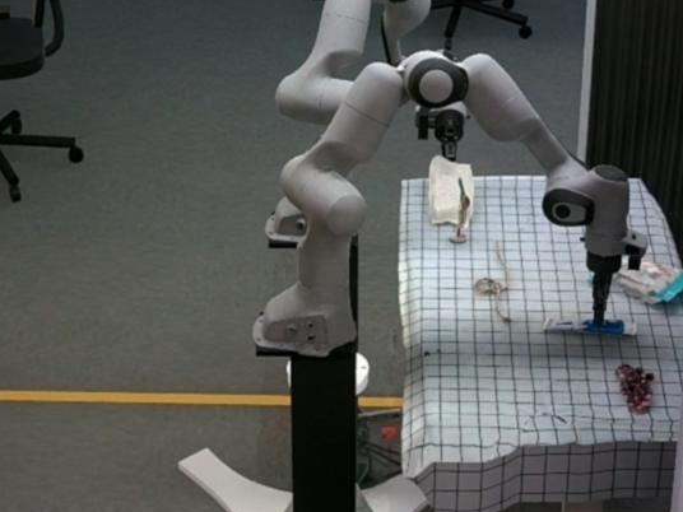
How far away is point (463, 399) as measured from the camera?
3670 millimetres

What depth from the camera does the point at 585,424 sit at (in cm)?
358.5

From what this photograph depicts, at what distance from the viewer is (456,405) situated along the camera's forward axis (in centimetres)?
364.8

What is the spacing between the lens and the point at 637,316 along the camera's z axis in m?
3.97

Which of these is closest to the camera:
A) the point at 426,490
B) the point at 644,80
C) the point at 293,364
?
the point at 426,490

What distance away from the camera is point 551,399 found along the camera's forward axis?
3669 mm

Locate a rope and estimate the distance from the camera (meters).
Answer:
[505,319], 3.942 meters

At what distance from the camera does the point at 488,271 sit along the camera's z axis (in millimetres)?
4157

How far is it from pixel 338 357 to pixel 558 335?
18.97 inches

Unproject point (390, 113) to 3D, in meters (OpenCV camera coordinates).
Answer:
(0.100, -0.290, 3.673)

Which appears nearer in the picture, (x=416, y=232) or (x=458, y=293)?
(x=458, y=293)

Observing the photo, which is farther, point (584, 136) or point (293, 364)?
point (584, 136)

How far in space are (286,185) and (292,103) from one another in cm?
44.7

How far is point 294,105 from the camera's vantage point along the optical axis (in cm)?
415.7

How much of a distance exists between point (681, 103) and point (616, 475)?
1383 millimetres

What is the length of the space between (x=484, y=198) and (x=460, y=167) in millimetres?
99

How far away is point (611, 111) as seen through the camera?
4.80m

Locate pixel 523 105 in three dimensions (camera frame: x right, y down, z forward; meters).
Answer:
(0.372, -0.310, 3.693)
